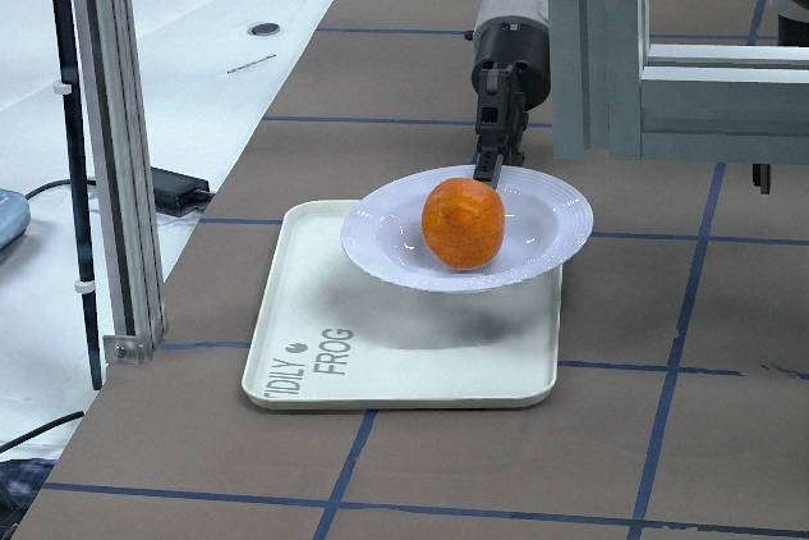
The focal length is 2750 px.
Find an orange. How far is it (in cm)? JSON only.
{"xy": [455, 213], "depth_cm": 235.7}
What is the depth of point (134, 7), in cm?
337.1
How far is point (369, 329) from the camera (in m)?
2.41
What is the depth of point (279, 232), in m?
2.60
